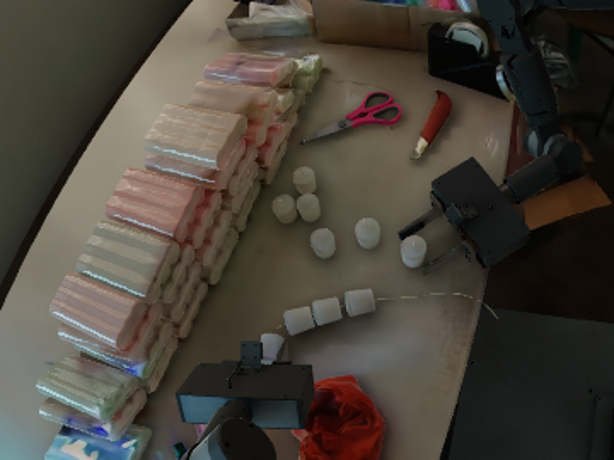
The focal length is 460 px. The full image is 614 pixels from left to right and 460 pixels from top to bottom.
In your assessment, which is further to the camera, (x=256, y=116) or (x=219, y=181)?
(x=256, y=116)

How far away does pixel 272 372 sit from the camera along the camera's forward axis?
1.811 ft

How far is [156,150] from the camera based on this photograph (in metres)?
0.718

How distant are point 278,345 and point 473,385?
1.846ft

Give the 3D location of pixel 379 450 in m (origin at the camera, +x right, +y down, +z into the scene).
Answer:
(0.101, 0.302, 0.573)

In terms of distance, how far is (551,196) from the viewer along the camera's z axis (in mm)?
1120

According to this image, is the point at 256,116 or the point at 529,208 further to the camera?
the point at 529,208

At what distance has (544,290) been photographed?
1.357m

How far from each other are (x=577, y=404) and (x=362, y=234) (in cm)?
70.5

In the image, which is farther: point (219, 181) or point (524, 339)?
point (524, 339)

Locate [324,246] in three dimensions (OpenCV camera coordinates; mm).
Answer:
(28, 25, 705)

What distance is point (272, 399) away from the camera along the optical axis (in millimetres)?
491

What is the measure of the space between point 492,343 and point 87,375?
2.854 ft

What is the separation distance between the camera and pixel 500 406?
0.931 m

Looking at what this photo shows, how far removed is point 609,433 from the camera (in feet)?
2.711

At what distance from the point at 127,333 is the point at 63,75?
70.66 inches

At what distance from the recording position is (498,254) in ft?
2.056
